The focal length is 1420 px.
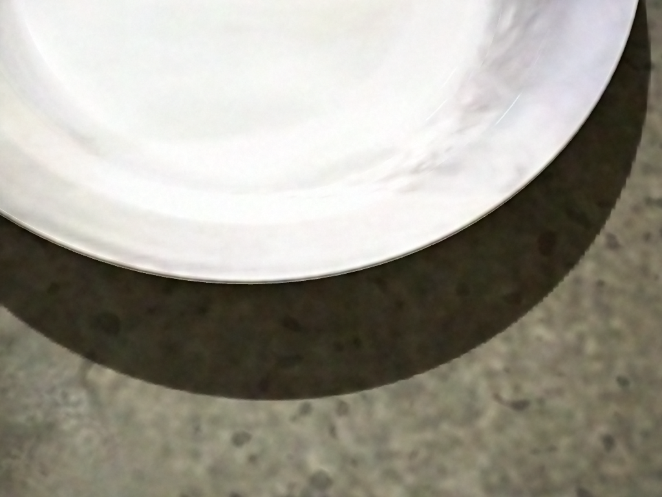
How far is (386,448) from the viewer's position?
387mm

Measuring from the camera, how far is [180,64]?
41.5cm

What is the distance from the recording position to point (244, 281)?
359 mm

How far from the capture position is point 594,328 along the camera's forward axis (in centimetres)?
40.4

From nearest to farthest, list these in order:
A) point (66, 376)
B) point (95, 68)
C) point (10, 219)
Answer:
point (10, 219) → point (66, 376) → point (95, 68)

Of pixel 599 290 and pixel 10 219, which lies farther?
pixel 599 290

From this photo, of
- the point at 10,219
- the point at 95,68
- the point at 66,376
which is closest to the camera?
the point at 10,219

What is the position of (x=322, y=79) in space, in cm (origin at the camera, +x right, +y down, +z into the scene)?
(-0.2, -5.0, 41.7)

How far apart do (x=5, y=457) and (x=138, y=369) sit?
4.2 cm

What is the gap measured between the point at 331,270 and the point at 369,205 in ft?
0.088

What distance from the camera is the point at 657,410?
0.397m

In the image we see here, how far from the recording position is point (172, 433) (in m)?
0.384

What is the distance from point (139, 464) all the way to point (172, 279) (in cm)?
5.3

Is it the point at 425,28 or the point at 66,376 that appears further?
the point at 425,28

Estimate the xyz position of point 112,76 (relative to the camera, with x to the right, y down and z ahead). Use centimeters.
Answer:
(-6.3, -5.0, 41.2)

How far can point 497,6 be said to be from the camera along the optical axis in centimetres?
42.6

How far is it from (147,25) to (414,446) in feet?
0.478

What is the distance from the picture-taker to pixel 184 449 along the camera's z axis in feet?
1.255

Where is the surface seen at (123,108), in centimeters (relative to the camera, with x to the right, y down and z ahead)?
(-6.0, -4.0, 40.9)

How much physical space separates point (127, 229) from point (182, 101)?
0.059m

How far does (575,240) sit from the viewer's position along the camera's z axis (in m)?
0.412

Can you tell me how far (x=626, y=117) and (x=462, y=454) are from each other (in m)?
0.116
